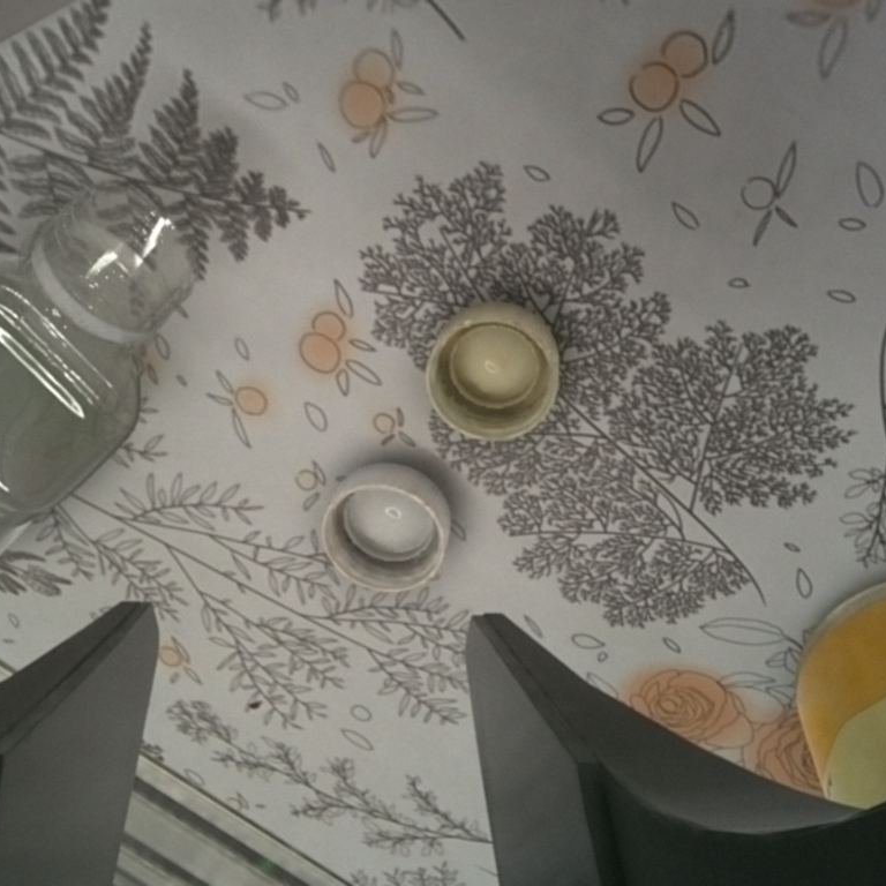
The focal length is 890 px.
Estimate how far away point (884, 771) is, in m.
0.18
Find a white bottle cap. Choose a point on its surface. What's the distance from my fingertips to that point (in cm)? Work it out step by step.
Where the fingertips would meet: at (315, 598), depth ≈ 14.5 cm
White bottle cap: at (389, 522), depth ≈ 24.2 cm
Ahead = object depth − fingertip depth = 24.2 − 14.5 = 9.7 cm
Right of the fingertips ≈ 1.4 cm
Down from the fingertips ≈ -0.4 cm
Straight-line distance = √(ahead² + right² + down²) = √(9.7² + 1.4² + (-0.4)²) = 9.8 cm
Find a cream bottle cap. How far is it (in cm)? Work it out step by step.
Position in the image: (465, 373)
Edge pixels: (492, 301), (492, 440)
Span in pixels = 440 − 301 = 139 px
Physical span ≈ 3.3 cm
Distance from the camera = focal length × physical span ÷ span in pixels = 890 × 3.3 ÷ 139 = 21.1 cm
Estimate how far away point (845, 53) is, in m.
0.17
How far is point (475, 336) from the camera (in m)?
0.21
